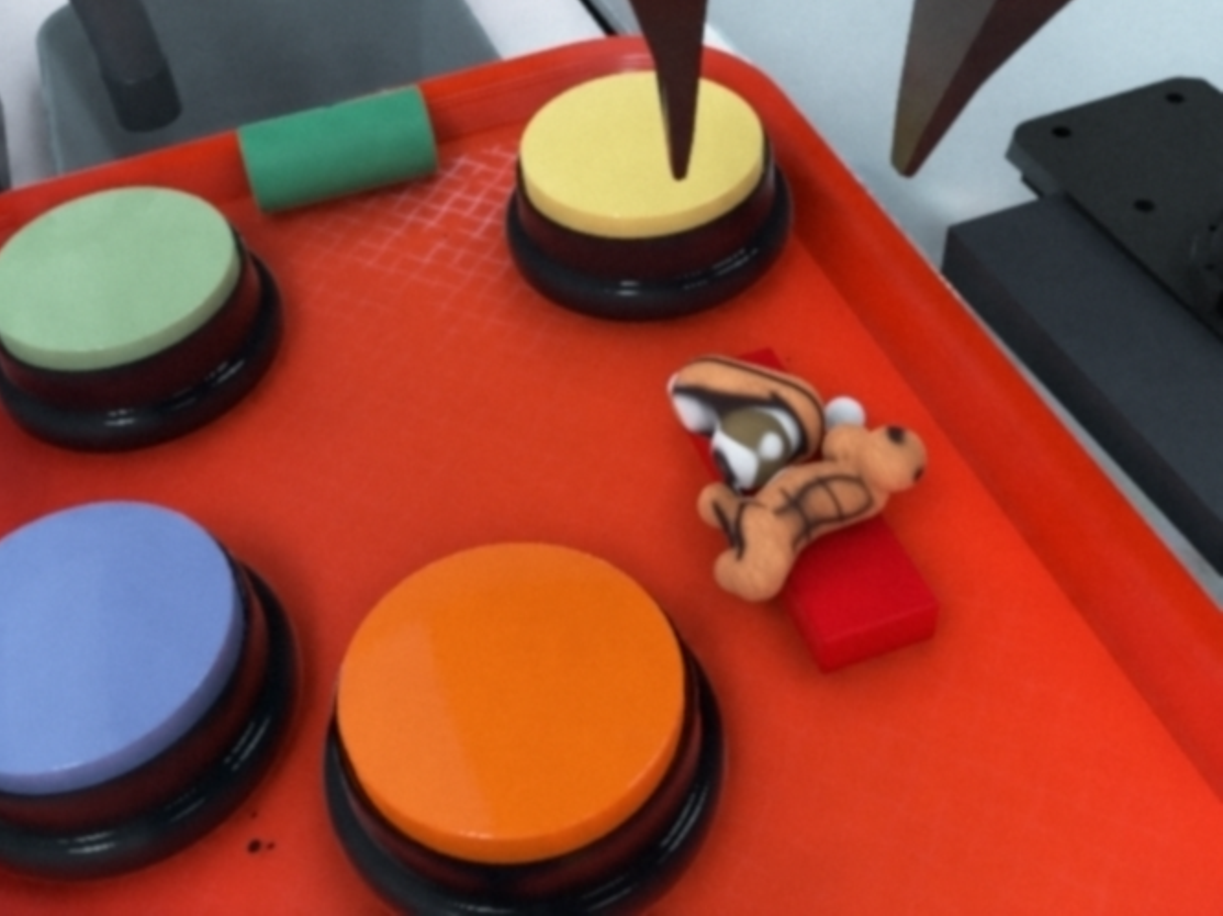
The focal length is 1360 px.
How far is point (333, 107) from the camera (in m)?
0.437
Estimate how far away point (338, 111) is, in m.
0.434
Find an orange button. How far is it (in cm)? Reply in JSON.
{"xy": [471, 777], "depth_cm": 25.7}
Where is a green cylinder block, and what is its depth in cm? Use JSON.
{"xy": [316, 144], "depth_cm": 42.9}
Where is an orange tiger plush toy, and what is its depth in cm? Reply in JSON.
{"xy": [715, 401], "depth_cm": 32.6}
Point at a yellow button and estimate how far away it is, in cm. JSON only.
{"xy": [616, 241], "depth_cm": 37.6}
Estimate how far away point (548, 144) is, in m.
0.395
